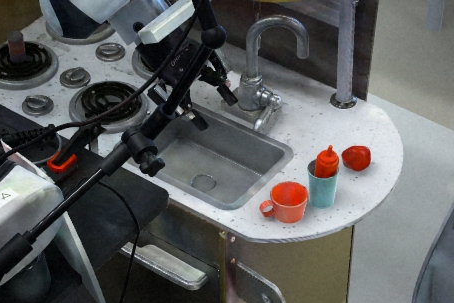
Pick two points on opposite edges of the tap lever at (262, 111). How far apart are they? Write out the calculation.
Physical span: about 6.2 cm
Edge pixels: (254, 124), (275, 94)
Span in the image = sqrt((275 - 254)^2 + (124 - 94)^2) = 37 px
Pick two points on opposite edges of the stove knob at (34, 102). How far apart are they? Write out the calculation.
Physical span: about 3.8 cm
Edge pixels: (27, 102), (49, 102)
Span in the image = 49 - 27 = 22 px
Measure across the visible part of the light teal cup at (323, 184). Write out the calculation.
Physical span: about 4.3 cm
Edge pixels: (308, 182), (335, 186)
Span in the image = sqrt((335 - 308)^2 + (186 - 182)^2) = 27 px
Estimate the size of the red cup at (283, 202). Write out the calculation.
Physical span: about 6.4 cm
Edge pixels: (278, 220), (290, 181)
Span in the image = sqrt((290 - 278)^2 + (220 - 181)^2) = 41 px
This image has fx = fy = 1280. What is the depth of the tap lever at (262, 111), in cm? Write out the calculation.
Depth = focal length * physical span / span in the image = 1280 * 6.2 / 37 = 214.5 cm
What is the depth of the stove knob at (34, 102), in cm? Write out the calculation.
Depth = focal length * physical span / span in the image = 1280 * 3.8 / 22 = 221.1 cm
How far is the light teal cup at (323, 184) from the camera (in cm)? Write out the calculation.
Depth = focal length * physical span / span in the image = 1280 * 4.3 / 27 = 203.9 cm
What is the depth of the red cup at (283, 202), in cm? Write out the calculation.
Depth = focal length * physical span / span in the image = 1280 * 6.4 / 41 = 199.8 cm
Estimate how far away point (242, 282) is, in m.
2.026
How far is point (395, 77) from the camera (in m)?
3.140
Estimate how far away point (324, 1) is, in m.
2.065
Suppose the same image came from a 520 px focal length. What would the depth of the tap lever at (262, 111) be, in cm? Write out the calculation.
Depth = focal length * physical span / span in the image = 520 * 6.2 / 37 = 87.1 cm
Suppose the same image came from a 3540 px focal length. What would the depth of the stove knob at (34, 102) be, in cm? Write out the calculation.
Depth = focal length * physical span / span in the image = 3540 * 3.8 / 22 = 611.5 cm
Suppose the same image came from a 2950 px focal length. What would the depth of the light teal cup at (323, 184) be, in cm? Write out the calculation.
Depth = focal length * physical span / span in the image = 2950 * 4.3 / 27 = 469.8 cm
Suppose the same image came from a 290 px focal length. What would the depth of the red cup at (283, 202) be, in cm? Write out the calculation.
Depth = focal length * physical span / span in the image = 290 * 6.4 / 41 = 45.3 cm
